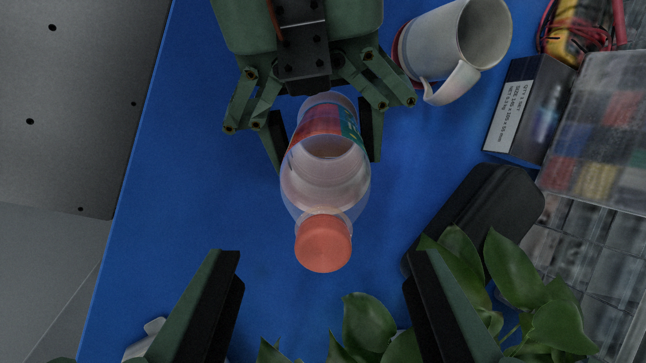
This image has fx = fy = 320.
Question: is the white mug at [424, 56] behind the spot at pixel [222, 262] depth-wise
Answer: Yes

Question: Looking at this photo, what's the depth of the spot at pixel [273, 87], in metres? Use a full sentence.
Answer: The camera is separated from the spot at pixel [273, 87] by 0.208 m.

Question: What is the depth value of the spot at pixel [105, 201], in metres? Use a full sentence.
Answer: The spot at pixel [105, 201] has a depth from the camera of 0.707 m.

Question: Compare the depth of the spot at pixel [246, 97] and the spot at pixel [505, 107]; which is closer to the camera? Use a full sentence.
Answer: In the comparison between the spot at pixel [246, 97] and the spot at pixel [505, 107], the closer to the camera is the spot at pixel [246, 97].

